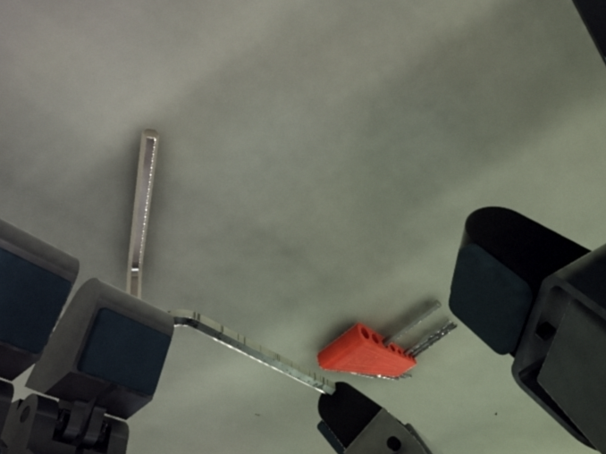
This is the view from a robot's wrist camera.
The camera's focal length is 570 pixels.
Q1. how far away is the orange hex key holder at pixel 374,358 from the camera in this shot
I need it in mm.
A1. 289

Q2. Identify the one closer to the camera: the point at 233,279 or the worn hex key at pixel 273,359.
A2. worn hex key at pixel 273,359

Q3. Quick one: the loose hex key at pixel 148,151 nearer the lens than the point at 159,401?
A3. Yes

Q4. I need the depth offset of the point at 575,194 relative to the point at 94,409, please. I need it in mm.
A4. 89

